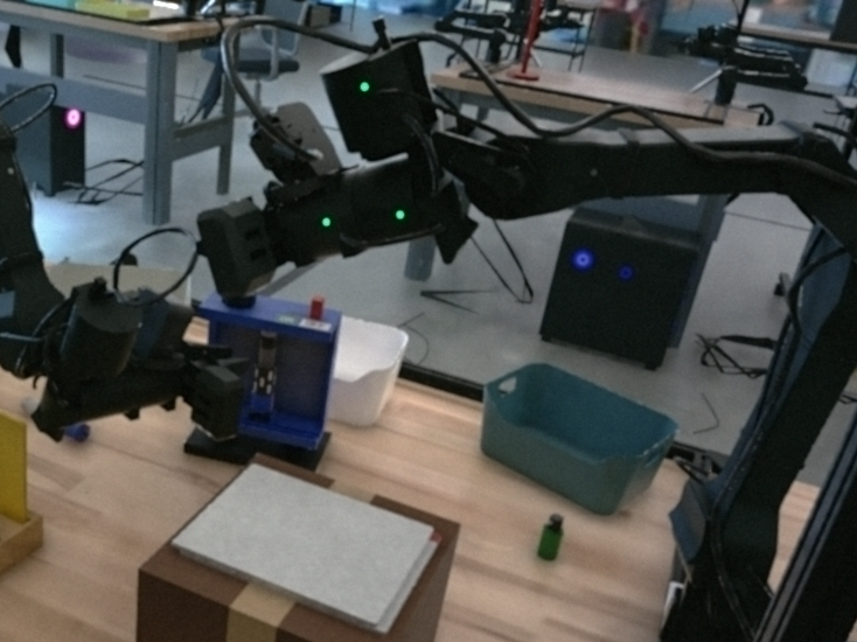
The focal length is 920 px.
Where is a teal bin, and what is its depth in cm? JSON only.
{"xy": [562, 418], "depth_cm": 112.9}
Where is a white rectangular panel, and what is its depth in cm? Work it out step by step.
Location: (302, 542)
Opposite edges: (213, 501), (406, 578)
Size in the image = sqrt((406 - 213)^2 + (578 - 501)^2) = 208 px
True size: about 16.0 cm
Depth = focal length * true size / size in the image = 920 * 16.0 / 208 = 70.8 cm
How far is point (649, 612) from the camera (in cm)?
86.4
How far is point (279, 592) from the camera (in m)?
0.64
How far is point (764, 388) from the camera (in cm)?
67.0
